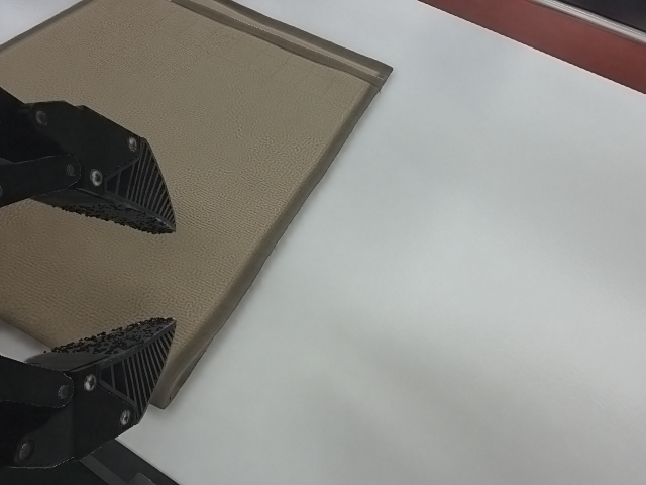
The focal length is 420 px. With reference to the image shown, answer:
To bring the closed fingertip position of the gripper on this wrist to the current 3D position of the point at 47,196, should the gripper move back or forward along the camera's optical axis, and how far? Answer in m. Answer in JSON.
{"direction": "back", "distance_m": 0.067}

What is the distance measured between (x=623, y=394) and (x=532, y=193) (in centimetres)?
18.1

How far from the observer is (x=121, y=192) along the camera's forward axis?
0.143 m

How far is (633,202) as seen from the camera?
40.5 cm

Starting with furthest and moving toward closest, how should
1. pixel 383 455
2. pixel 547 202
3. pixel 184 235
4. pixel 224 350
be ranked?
1. pixel 547 202
2. pixel 184 235
3. pixel 224 350
4. pixel 383 455

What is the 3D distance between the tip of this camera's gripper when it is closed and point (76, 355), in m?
0.067

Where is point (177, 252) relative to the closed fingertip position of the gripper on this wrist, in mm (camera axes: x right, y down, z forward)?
(-32, -9, 106)

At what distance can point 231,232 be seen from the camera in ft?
1.050

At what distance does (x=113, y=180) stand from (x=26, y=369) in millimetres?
62

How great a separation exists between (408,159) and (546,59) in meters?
0.281

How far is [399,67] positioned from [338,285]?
29.0cm

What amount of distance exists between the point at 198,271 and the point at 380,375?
0.143 m

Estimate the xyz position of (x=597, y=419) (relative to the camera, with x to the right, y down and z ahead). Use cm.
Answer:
(18.3, 11.8, 28.3)

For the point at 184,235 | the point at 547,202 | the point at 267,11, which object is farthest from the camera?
the point at 267,11

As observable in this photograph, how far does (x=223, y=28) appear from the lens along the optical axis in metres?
0.464

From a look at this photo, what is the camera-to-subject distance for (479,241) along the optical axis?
0.354 metres

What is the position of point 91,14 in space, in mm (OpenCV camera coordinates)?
(-244, -239, 447)

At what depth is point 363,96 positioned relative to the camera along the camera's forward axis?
0.430m

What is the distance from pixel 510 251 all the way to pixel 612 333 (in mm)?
94

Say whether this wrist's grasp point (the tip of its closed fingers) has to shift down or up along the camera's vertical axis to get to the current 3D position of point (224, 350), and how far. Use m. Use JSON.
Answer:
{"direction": "down", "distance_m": 0.054}

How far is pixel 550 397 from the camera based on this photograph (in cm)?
28.7

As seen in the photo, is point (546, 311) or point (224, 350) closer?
point (224, 350)

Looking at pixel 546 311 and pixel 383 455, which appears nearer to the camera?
pixel 383 455

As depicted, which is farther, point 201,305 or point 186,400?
point 201,305

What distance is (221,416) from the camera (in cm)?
25.4

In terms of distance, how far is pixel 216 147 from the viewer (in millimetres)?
366

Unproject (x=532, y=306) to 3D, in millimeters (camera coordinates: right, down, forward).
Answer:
(160, 49, 326)
